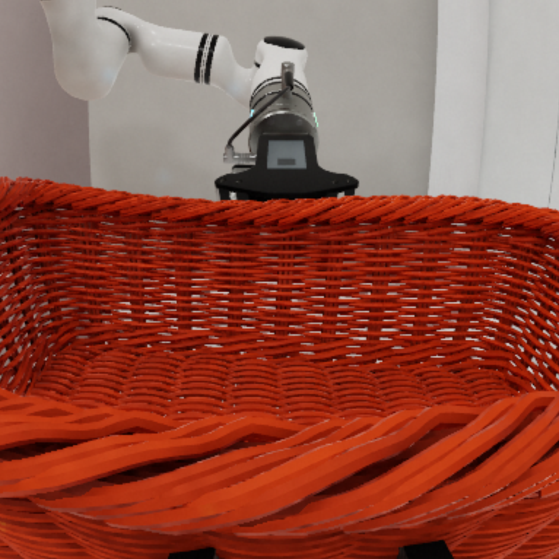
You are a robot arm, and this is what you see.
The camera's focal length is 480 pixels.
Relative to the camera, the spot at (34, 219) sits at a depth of 21.6 cm.
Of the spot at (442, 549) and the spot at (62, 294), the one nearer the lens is the spot at (442, 549).
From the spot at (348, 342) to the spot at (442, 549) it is 16.7 cm.
